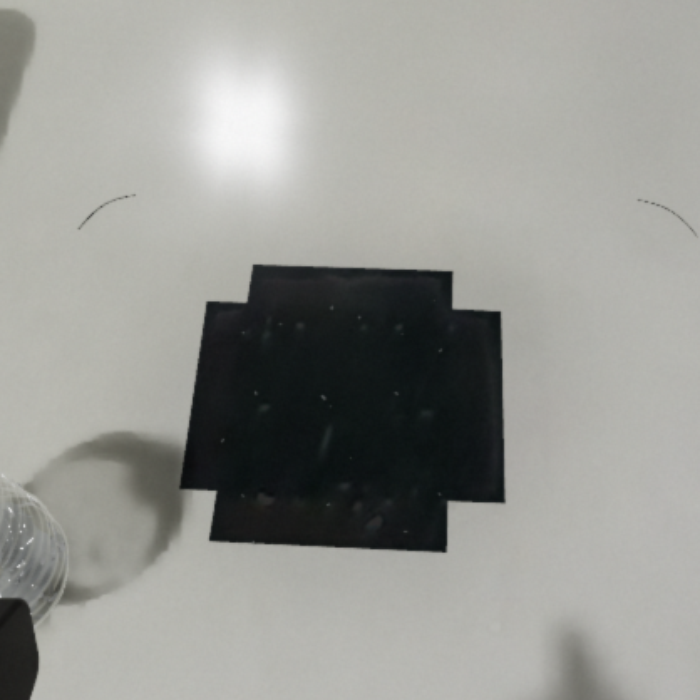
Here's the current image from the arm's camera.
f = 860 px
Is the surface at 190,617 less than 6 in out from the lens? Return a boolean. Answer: False
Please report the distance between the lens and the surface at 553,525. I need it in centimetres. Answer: I'd say 37 cm.
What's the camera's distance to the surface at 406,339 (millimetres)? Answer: That's 424 mm.
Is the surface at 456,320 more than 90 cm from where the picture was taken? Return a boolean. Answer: False
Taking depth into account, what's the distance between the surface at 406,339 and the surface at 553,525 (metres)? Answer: It comes to 0.11 m.
